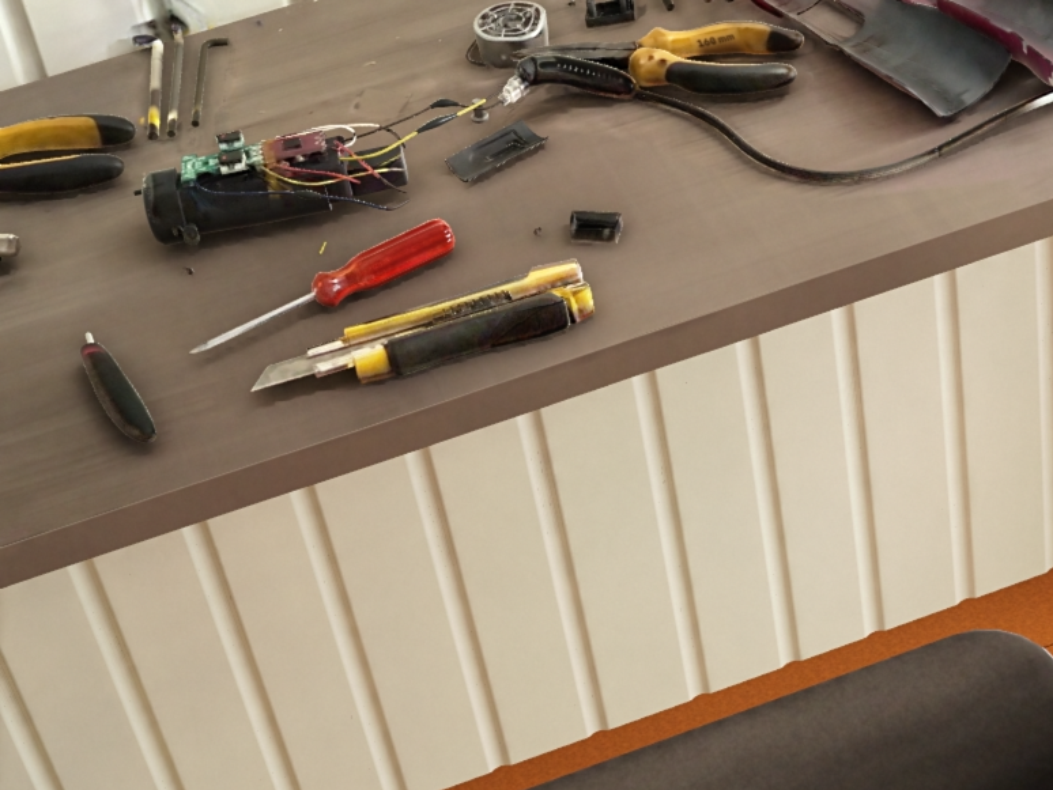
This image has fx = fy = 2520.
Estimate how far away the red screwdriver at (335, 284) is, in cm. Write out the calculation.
Physical size ≈ 15.1 cm
Opposite edges: (189, 352), (451, 231)
Size in the image = sqrt((451 - 189)^2 + (352 - 231)^2) = 289 px
Distance from the camera = focal length * physical size / size in the image = 2520 * 15.1 / 289 = 131.7 cm
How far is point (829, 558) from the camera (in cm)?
203.3
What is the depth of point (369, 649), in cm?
191.7
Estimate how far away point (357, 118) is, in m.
1.447
